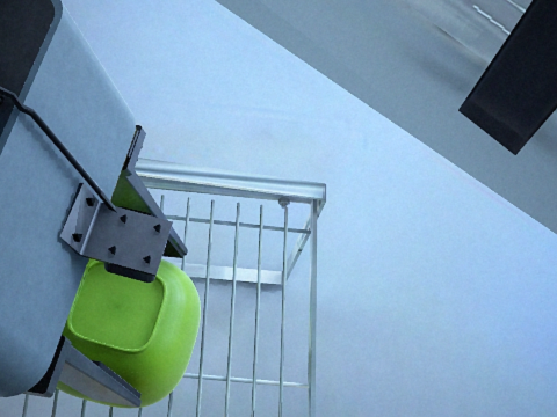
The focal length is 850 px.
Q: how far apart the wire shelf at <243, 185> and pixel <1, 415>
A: 262 millimetres
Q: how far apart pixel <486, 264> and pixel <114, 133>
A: 447 millimetres
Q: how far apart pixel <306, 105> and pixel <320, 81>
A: 32 millimetres
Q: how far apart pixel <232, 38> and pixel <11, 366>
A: 522 millimetres
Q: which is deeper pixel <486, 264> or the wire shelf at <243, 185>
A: pixel <486, 264>
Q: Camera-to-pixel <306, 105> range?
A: 792 millimetres
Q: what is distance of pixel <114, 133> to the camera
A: 401 millimetres
